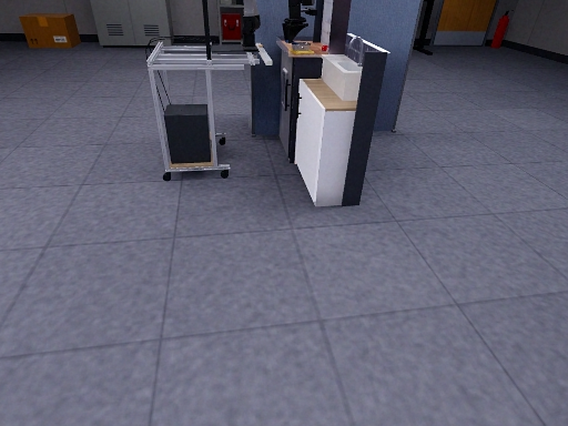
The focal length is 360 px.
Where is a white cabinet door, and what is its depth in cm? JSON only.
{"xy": [305, 99], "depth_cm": 172.7}
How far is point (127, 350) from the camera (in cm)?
105.5
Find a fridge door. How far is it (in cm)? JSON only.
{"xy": [287, 91], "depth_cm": 195.6}
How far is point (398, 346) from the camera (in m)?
1.098
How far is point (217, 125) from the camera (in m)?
2.553
